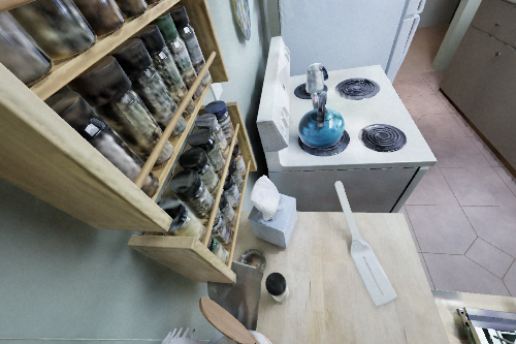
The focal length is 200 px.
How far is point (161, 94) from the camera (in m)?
0.243
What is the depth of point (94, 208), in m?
0.182
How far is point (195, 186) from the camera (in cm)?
29.7
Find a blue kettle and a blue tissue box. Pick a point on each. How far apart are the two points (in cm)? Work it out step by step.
Blue kettle: pixel (313, 131), depth ≈ 81.3 cm
Blue tissue box: pixel (275, 207), depth ≈ 55.9 cm
Gap in the image plane ≈ 31.4 cm
Depth gap = 81.3 - 55.9 = 25.4 cm
Total distance = √(gap in the image plane² + depth gap²) = √(31.4² + 25.4²) = 40.4 cm
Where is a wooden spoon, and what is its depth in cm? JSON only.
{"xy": [229, 331], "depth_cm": 31.7}
